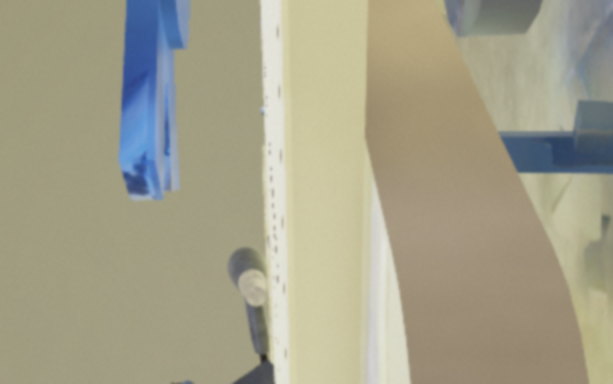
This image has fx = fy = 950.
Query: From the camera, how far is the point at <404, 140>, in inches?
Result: 5.6 in
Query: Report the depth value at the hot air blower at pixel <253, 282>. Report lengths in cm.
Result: 142.2 cm
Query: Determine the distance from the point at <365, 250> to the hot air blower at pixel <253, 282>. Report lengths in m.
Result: 1.282 m
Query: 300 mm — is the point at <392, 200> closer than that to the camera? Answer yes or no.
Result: Yes
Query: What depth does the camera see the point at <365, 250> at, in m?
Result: 0.149 m
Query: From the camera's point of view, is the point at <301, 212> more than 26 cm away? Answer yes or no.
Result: No
